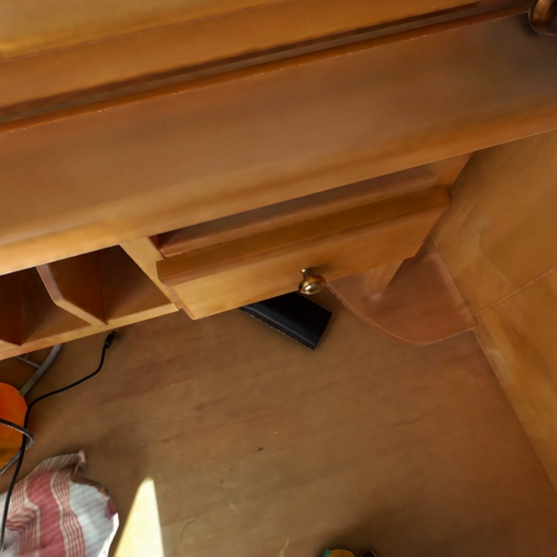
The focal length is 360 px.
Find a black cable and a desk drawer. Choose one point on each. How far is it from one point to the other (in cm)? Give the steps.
Black cable: at (105, 346), depth ≈ 43.5 cm
Desk drawer: at (206, 292), depth ≈ 26.5 cm
Difference in the image plane ≈ 17.2 cm
Depth difference = 43.5 - 26.5 = 17.0 cm
Straight-line distance = sqrt(difference in the image plane^2 + depth difference^2) = sqrt(17.2^2 + 17.0^2) = 24.2 cm
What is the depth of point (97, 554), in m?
0.345
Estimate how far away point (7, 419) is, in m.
0.392
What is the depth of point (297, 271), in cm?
27.9
